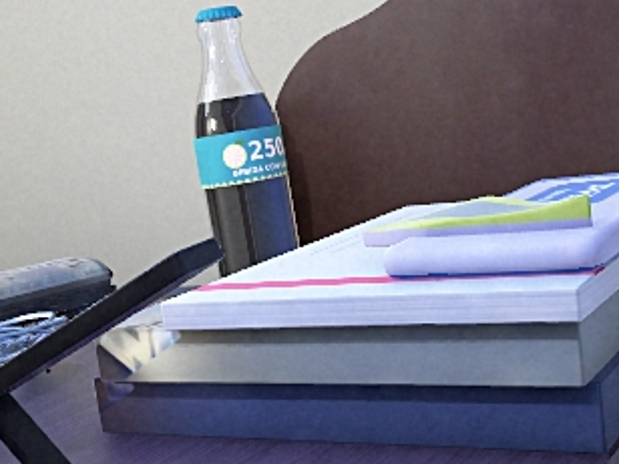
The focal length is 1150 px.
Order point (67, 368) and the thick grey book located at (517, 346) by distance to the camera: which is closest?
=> thick grey book located at (517, 346)
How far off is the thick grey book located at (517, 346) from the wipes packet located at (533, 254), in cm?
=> 3.4
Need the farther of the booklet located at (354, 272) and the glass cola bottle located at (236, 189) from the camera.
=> glass cola bottle
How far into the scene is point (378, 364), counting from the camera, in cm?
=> 42.9
